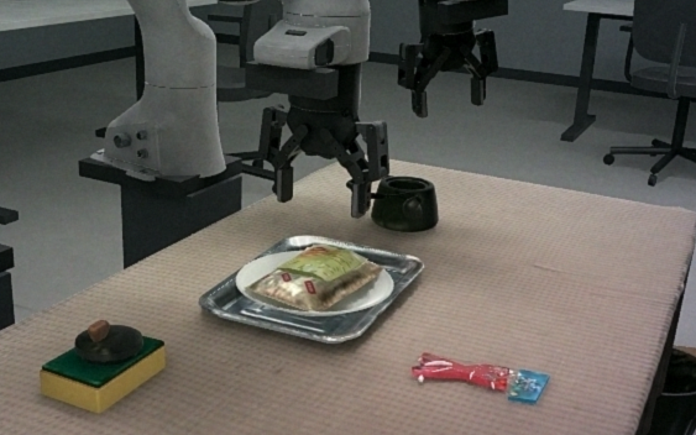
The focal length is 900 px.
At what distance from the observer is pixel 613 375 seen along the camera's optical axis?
0.903 meters

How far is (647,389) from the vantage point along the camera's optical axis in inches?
34.64

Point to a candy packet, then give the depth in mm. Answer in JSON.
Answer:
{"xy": [507, 386], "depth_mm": 859}

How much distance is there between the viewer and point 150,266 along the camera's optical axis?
111.2 centimetres

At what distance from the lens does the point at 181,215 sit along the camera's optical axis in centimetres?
140.3

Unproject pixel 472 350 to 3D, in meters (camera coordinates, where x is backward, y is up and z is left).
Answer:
(-0.940, -0.139, -0.131)

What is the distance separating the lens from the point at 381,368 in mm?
892

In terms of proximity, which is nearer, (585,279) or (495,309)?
(495,309)

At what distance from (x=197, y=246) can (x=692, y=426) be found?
1.258 m

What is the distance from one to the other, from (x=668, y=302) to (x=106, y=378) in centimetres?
66.8

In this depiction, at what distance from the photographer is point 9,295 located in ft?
3.554

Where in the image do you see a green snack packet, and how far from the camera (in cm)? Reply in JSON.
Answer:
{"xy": [338, 263], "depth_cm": 100.0}

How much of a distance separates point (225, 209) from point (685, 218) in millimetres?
732

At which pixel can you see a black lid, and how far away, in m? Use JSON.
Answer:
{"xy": [103, 349], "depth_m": 0.812}

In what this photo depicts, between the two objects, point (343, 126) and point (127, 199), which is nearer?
point (343, 126)

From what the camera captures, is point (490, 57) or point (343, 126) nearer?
point (343, 126)

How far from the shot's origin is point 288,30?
2.831 ft

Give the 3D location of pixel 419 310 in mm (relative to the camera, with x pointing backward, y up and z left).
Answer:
(-1026, -107, -82)

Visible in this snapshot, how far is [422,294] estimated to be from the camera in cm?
106.9

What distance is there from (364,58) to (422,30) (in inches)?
12.90
